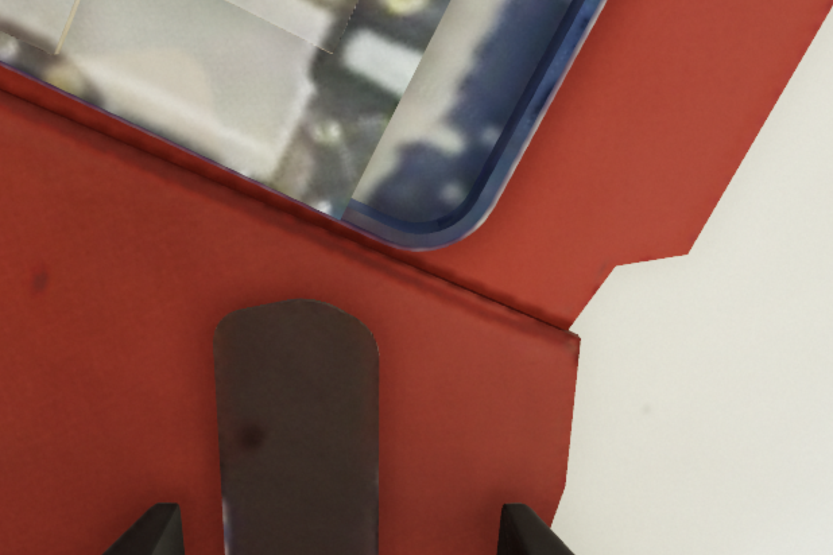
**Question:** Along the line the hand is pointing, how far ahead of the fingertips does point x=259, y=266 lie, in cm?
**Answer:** 0.9 cm

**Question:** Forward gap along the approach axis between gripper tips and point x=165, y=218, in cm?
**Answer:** 1.0 cm

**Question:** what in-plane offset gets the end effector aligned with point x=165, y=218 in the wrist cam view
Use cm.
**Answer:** Left 2.0 cm, then up 4.0 cm

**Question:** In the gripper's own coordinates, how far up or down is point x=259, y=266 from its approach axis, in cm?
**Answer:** Up 3.4 cm

